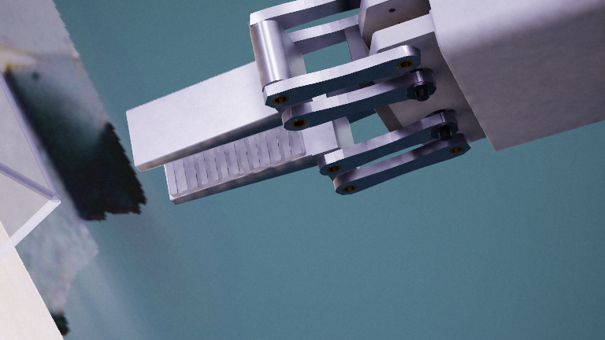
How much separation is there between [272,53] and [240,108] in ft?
0.103

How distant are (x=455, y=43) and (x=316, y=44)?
0.210ft

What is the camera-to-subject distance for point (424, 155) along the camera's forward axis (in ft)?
2.044

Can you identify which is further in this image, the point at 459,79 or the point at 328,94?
the point at 328,94

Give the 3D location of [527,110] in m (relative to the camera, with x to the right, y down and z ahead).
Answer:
(0.080, -0.021, 0.597)

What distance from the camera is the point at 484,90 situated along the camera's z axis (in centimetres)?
57.7

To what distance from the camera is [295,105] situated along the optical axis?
57.9cm

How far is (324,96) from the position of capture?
623mm

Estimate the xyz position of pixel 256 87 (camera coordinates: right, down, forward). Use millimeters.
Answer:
(-16, -29, 589)

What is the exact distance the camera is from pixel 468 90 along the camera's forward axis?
0.575 metres

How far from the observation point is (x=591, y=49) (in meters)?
0.564

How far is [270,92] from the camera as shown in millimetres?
560

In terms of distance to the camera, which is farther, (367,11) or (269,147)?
(269,147)

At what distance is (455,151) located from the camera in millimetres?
626

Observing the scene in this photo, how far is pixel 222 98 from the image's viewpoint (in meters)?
0.593

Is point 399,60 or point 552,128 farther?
point 552,128

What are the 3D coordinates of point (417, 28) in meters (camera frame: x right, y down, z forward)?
(0.038, -0.047, 0.554)

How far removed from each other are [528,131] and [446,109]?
0.031 m

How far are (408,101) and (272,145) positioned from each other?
5.7 cm

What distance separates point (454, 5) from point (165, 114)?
0.381 ft

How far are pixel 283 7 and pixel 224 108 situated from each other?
0.145 ft
